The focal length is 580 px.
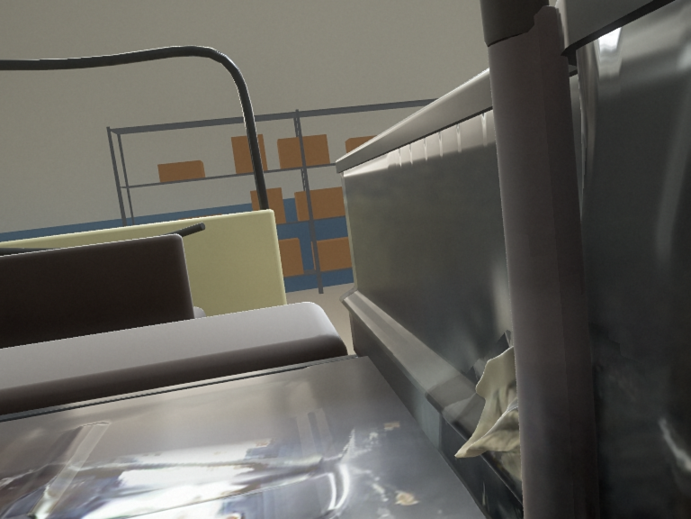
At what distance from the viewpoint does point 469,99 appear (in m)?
0.360

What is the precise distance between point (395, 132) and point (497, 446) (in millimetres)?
348

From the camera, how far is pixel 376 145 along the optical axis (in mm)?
647

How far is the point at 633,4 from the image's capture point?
155 mm

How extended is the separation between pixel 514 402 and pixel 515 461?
0.130 ft

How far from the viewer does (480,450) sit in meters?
0.306

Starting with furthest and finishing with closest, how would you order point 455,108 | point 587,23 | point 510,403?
point 455,108
point 510,403
point 587,23

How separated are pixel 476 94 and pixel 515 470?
0.708 ft

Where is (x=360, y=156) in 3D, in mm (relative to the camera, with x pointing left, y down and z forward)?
(-20, -135, 753)

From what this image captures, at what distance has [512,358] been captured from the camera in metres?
0.335

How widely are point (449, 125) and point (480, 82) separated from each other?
0.073 metres

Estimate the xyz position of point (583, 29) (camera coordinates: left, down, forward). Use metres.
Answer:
(-0.076, -0.074, 0.181)

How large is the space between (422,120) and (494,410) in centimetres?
23.7

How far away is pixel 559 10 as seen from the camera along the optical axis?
0.653 ft

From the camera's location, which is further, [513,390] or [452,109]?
[452,109]

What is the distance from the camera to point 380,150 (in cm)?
63.2

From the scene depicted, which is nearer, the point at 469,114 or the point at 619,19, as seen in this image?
the point at 619,19

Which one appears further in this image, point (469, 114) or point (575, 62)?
point (469, 114)

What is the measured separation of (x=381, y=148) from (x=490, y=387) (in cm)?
33.3

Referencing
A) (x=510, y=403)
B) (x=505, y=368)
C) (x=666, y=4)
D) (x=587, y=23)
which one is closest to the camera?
(x=666, y=4)

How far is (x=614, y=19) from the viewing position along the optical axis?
0.165 metres

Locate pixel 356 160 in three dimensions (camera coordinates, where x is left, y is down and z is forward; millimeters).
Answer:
(-16, -134, 784)

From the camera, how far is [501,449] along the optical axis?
27.9 centimetres
